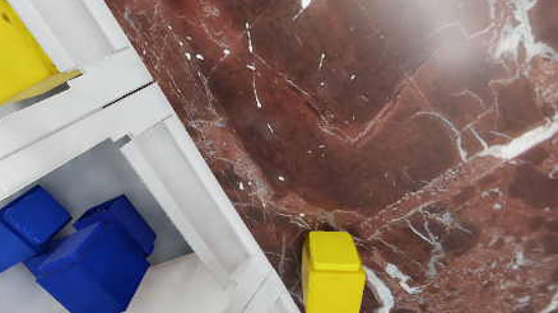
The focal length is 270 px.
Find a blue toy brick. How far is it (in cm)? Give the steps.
Position in the image: (93, 255)
Endpoints: (63, 240), (128, 305)
Apparent size = sqrt((128 - 63)^2 + (305 - 240)^2) = 92 px
Physical size ≈ 5.3 cm
Depth = focal length * physical size / apparent size = 270 * 5.3 / 92 = 15.6 cm
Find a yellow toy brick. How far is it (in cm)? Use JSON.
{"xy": [333, 252], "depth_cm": 16.1}
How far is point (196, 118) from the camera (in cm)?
15.6
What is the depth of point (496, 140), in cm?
14.9
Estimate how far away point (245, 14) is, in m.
0.133
